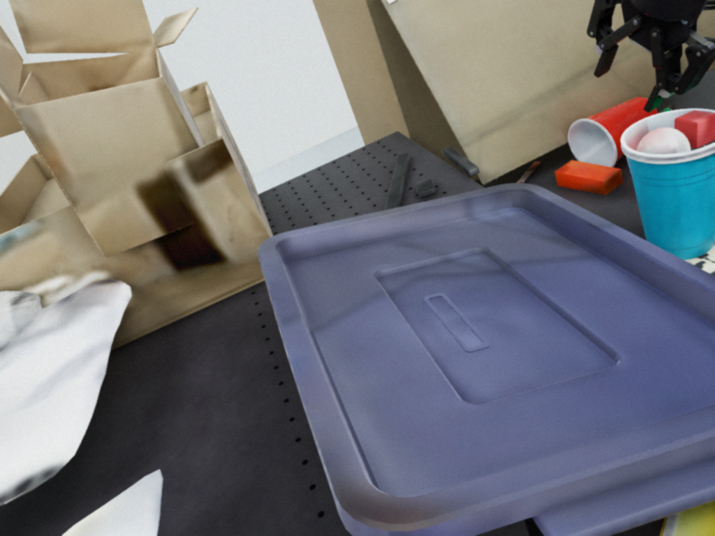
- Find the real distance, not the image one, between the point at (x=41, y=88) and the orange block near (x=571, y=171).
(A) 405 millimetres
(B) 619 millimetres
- (B) 619 millimetres
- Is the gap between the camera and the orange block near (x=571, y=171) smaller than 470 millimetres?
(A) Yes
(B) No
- (B) No
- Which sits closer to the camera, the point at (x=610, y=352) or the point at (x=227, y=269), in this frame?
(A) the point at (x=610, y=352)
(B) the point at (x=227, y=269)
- (A) the point at (x=610, y=352)
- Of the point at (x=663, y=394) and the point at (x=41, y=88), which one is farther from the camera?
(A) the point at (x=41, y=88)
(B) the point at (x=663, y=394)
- (A) the point at (x=41, y=88)
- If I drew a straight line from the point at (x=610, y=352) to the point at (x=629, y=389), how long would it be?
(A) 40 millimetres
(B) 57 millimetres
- (A) 40 millimetres
